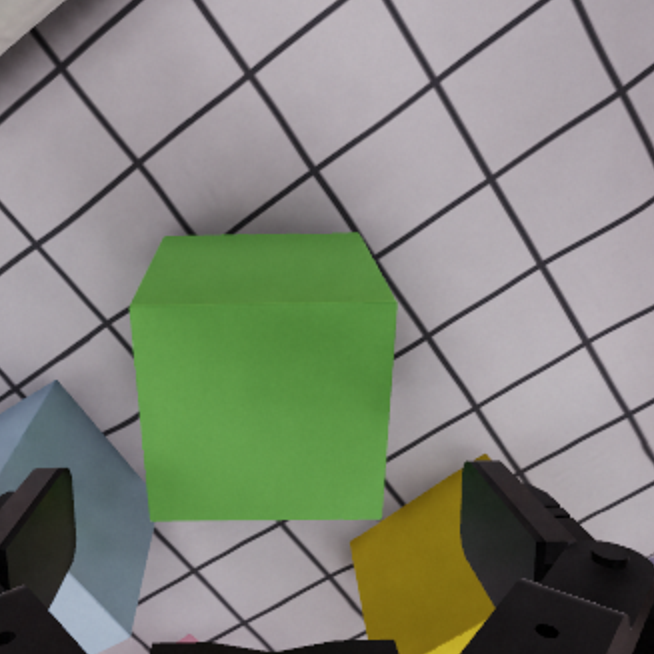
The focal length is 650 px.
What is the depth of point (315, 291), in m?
0.177
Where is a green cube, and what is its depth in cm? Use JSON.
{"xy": [293, 397], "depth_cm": 18.0}
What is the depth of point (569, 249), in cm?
23.3
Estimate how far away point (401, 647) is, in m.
0.225
